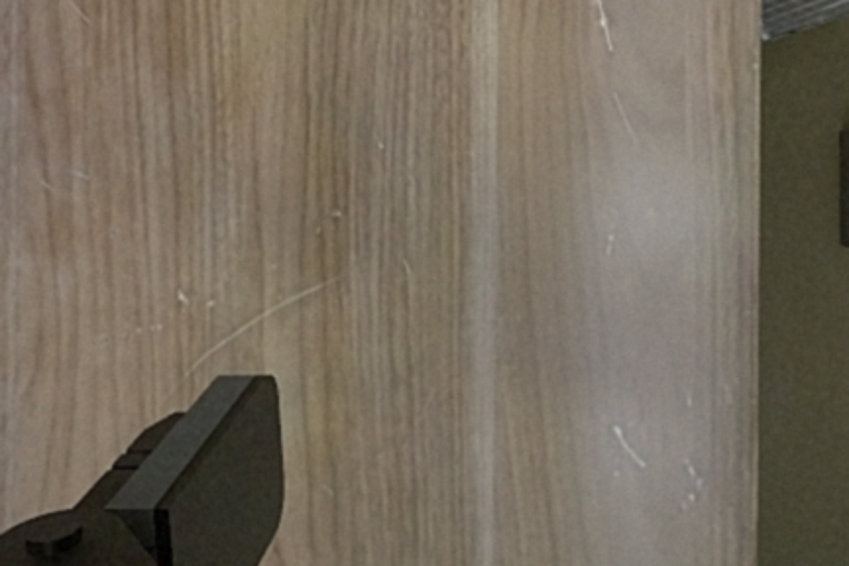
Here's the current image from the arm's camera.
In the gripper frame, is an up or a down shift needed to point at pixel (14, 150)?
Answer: Go down.
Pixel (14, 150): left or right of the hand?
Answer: Looks like left.
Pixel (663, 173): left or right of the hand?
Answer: Looks like right.
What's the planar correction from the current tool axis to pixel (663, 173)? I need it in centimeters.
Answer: Move 3.2 centimeters right and 2.6 centimeters down.
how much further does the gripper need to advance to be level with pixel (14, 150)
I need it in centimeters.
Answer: Roughly 29.0 centimeters ahead of the tips.
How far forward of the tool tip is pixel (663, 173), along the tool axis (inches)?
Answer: 11.2 inches ahead.
